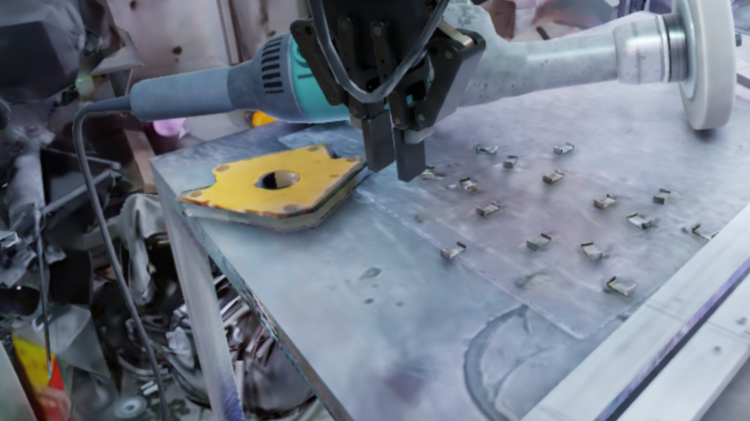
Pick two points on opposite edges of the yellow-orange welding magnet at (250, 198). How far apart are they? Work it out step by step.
Real size ≈ 14.1 cm
Edges: (182, 212), (371, 174)
Size in pixels = √((371 − 182)² + (212 − 174)²) = 193 px
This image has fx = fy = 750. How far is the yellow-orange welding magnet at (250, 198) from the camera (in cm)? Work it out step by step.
Depth = focal length × real size ÷ size in pixels = 750 × 14.1 ÷ 193 = 54.8 cm
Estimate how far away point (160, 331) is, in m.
1.507
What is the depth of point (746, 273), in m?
0.452
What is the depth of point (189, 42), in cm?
226.3
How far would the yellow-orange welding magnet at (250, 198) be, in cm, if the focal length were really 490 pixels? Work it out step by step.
Depth = focal length × real size ÷ size in pixels = 490 × 14.1 ÷ 193 = 35.8 cm
